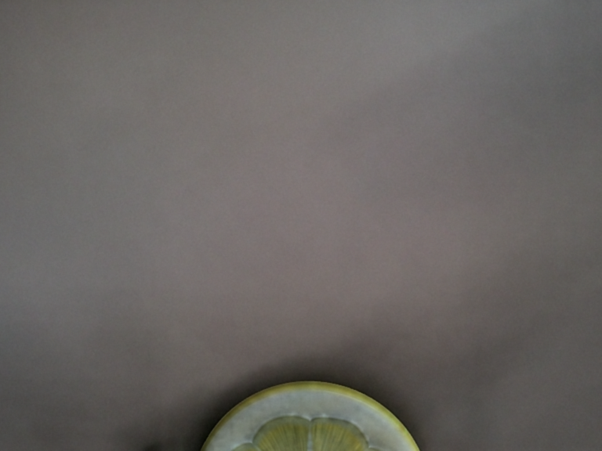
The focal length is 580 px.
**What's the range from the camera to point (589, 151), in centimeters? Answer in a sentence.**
From the viewpoint of this photo, point (589, 151) is 13.3 cm away.

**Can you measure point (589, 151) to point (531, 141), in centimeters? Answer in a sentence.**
The distance of point (589, 151) from point (531, 141) is about 1.4 cm.

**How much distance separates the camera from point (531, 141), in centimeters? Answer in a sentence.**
Point (531, 141) is at a depth of 13.4 cm.

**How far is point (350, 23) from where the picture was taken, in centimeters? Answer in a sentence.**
The distance between the lens and point (350, 23) is 13.6 cm.

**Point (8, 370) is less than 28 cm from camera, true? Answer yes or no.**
yes

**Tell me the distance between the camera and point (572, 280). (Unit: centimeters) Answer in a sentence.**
The camera depth at point (572, 280) is 13.5 cm.

